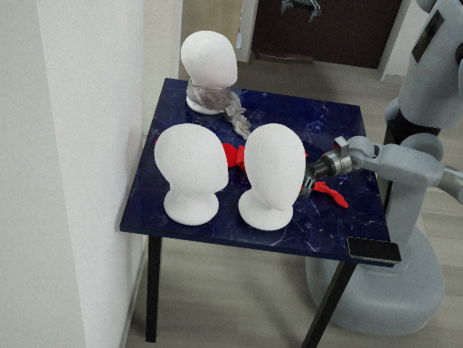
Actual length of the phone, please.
0.5 ft
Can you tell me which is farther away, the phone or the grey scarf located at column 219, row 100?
the grey scarf
